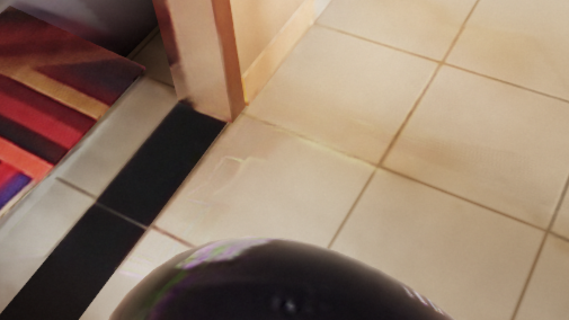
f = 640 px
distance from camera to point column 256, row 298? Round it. 0.4 m
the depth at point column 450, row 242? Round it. 1.1 m
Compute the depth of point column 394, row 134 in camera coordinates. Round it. 1.2 m
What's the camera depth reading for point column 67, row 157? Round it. 1.2 m
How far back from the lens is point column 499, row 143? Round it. 1.2 m
